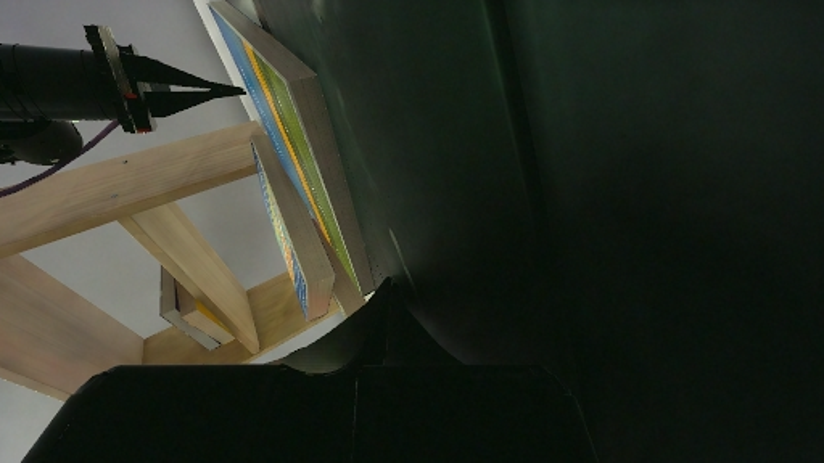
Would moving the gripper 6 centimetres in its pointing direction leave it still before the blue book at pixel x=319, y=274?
yes
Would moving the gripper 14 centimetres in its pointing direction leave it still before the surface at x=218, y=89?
yes
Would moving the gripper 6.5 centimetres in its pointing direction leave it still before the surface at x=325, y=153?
no
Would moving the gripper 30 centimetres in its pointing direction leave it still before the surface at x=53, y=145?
no
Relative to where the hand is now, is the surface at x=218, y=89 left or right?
left
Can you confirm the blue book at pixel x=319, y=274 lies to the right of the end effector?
no
